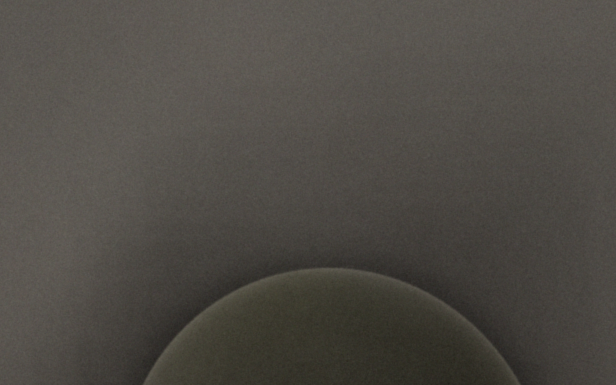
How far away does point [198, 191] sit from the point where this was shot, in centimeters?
13.6cm

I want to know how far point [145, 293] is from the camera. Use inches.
5.3in

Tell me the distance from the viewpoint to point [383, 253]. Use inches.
5.4in

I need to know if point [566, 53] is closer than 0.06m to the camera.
No

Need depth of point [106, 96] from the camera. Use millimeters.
137mm

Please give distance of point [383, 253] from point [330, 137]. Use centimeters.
1.8cm

